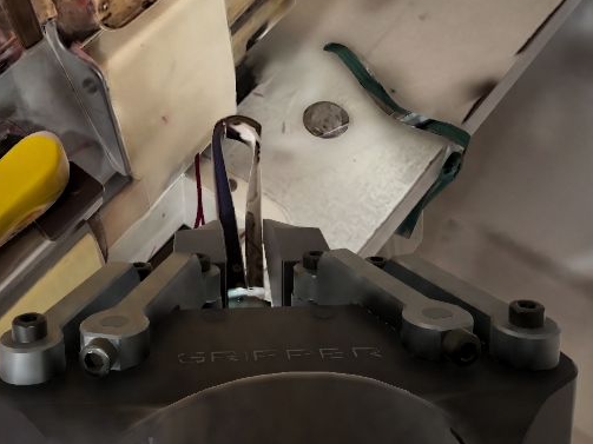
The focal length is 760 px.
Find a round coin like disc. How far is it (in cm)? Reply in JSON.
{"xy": [320, 114], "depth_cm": 36.6}
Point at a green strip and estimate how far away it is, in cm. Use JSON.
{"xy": [409, 220], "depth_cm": 43.0}
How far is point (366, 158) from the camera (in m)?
0.354
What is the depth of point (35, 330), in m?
0.115
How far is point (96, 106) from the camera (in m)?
0.284
